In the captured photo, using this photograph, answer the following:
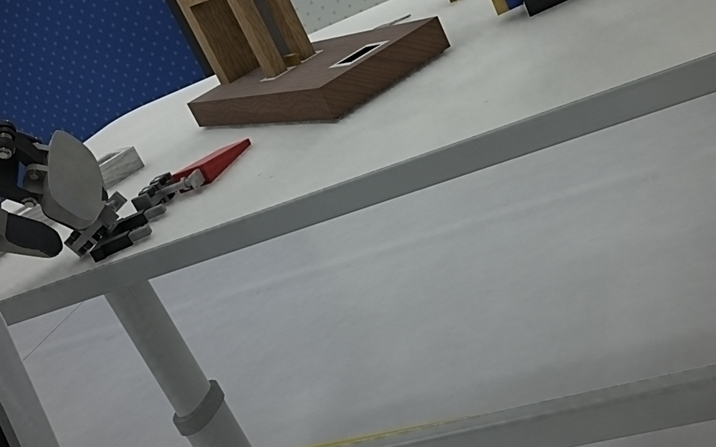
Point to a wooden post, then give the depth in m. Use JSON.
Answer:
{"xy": [273, 66], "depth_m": 0.766}

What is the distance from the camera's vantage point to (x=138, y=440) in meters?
1.85

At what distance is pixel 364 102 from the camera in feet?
2.19

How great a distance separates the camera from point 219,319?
2.25m

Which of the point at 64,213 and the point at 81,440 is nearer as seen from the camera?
the point at 64,213

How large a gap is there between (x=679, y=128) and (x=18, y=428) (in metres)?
1.91

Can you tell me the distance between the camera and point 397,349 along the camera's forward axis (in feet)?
5.59

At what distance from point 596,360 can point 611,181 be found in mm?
638

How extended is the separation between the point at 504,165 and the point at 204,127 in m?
1.52

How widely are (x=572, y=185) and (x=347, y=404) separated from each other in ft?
2.38

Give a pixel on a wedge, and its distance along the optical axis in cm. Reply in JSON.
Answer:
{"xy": [216, 164], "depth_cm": 66.4}

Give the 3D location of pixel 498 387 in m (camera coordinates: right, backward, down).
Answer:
(0.211, -1.449, 0.246)

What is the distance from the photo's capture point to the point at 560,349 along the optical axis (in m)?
1.46

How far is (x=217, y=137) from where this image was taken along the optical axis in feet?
2.62

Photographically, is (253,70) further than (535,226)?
No

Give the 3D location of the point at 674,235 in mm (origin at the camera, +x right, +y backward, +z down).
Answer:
(535, -1623, 20)

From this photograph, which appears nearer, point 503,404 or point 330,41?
point 330,41

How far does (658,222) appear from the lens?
168.9 cm

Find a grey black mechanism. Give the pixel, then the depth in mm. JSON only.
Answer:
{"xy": [158, 185], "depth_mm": 655}

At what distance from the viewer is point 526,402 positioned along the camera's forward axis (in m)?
1.38
